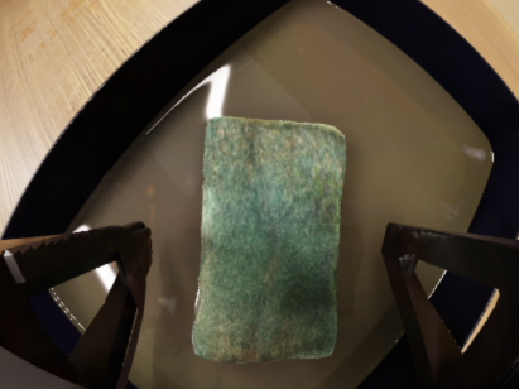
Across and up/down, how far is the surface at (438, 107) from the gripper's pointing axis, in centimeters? 10.4 centimeters right, 5.5 centimeters up
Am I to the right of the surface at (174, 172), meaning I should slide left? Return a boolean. True
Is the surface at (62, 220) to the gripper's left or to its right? Left
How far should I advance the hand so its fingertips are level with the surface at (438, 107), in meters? 0.049 meters
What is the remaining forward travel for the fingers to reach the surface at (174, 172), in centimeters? 2.8 centimeters
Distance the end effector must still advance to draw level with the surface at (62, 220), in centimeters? 0.8 centimeters
